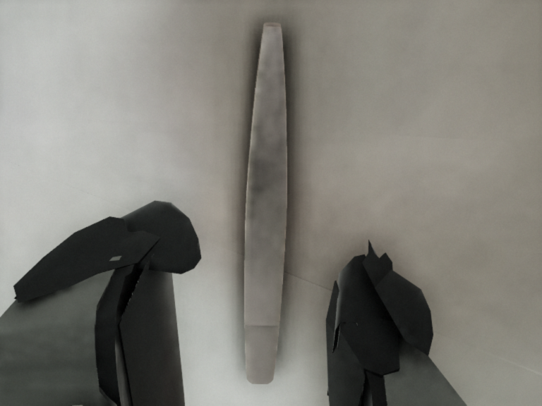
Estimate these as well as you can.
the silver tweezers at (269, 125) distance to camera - 5.1 in
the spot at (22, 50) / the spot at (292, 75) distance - 2.2 in
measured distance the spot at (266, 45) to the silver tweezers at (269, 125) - 0.6 in
